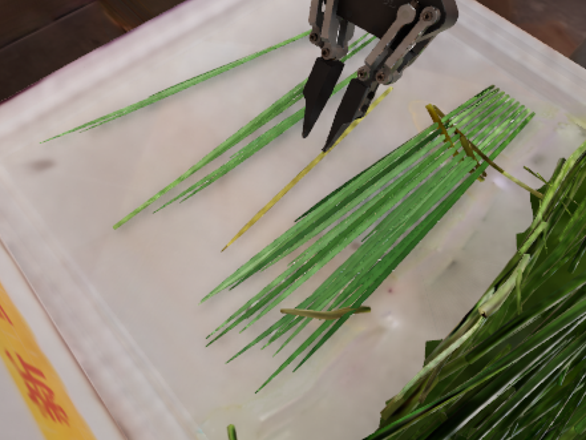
true distance the spot at pixel (383, 332) to the white foam container located at (96, 295):
20 cm
lens-to-green onion stalk located at (289, 100) distance:
43 cm
farther target (the white foam container located at (96, 295), the yellowish wilted leaf located at (375, 103)):
the yellowish wilted leaf
nearer item, the spot at pixel (322, 415) vs the spot at pixel (304, 122):
the spot at pixel (322, 415)
straight-line distance the yellowish wilted leaf located at (375, 103) to the green onion stalk located at (289, 100):
7 cm
the spot at pixel (383, 332) z-depth:
34 cm
